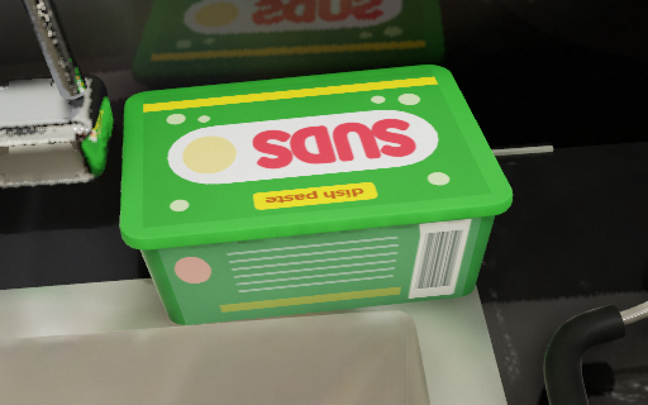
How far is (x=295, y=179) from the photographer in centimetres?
37.2

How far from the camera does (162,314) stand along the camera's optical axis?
39.2 centimetres

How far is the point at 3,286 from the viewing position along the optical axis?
16.17 inches

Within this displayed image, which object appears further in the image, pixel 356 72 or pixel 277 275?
pixel 356 72

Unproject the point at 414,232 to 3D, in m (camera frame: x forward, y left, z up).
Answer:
(0.363, -0.034, -0.011)

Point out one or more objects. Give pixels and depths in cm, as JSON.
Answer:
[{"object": "chrome tap", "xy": [47, 122], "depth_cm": 36.6}]

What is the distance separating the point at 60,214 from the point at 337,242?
0.497 feet

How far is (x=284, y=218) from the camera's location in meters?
0.354

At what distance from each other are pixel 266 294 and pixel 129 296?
6.1 centimetres

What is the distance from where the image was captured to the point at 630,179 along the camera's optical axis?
0.448 metres

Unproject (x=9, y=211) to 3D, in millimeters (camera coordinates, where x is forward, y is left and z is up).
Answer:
(451, 145, -4)

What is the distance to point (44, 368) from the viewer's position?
1.296 ft

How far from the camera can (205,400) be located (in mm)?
412

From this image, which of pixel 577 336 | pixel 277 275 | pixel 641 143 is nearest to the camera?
pixel 577 336

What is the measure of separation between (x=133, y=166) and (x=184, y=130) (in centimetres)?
2.9

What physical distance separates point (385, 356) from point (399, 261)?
50 millimetres

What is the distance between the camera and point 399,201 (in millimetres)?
358

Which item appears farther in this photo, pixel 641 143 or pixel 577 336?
pixel 641 143
